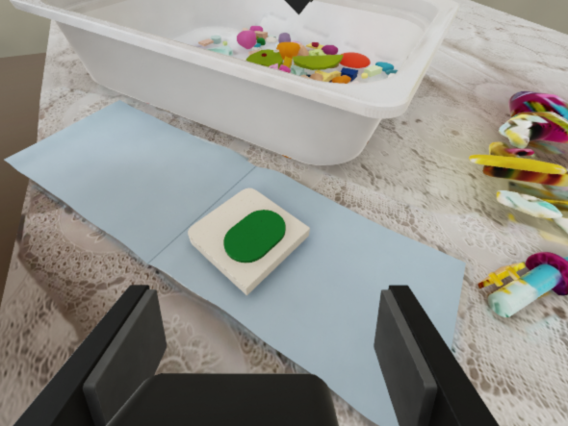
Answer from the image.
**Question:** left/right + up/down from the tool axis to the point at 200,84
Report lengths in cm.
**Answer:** left by 7.4, up by 7.8

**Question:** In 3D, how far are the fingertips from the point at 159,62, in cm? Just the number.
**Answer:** 27.0

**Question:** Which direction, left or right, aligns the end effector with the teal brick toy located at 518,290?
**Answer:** right

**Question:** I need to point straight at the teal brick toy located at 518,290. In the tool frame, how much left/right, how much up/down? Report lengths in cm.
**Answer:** right by 15.6, down by 4.6

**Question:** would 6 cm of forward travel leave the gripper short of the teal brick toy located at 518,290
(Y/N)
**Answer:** Y

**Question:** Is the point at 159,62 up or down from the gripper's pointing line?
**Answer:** up

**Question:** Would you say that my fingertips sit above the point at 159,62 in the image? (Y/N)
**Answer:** N

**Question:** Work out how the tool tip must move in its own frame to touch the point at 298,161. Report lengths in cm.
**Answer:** right by 1.7, up by 0.7, forward by 20.4

